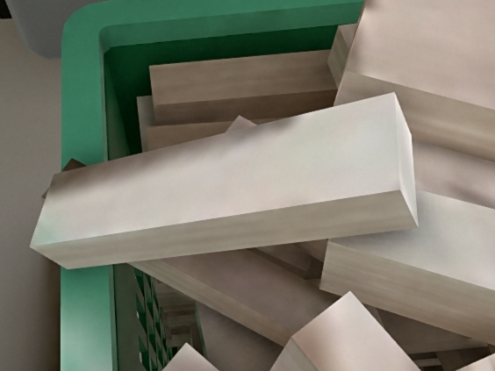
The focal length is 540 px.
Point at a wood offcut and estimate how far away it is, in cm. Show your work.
Position in the image: (247, 173)
Edges: (214, 136), (227, 250)
Size in the image = √((227 − 214)² + (250 − 136)²) = 115 px
Actual size ≈ 2.9 cm
Depth = focal length × actual size ÷ size in the image = 540 × 2.9 ÷ 115 = 13.6 cm
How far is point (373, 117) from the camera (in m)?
0.115
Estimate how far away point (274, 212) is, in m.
0.117
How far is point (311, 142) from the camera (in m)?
0.120
